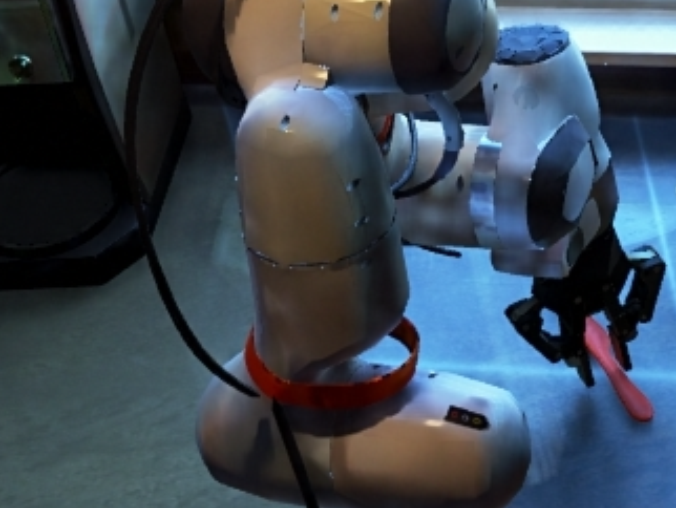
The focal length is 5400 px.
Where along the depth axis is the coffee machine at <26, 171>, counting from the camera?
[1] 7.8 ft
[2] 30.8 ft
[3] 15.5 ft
3
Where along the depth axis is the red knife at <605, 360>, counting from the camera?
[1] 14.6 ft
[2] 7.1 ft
1
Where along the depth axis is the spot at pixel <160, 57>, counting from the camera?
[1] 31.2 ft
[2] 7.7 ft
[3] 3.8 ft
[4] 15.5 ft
4
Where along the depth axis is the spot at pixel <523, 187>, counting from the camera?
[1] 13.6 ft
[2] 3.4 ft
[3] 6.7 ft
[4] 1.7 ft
1
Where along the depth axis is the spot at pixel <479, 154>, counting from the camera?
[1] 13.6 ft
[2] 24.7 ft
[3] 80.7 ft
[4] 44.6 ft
1
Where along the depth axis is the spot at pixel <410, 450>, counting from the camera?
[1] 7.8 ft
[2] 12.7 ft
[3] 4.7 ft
2
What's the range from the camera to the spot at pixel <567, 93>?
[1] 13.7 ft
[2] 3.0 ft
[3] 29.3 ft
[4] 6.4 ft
1
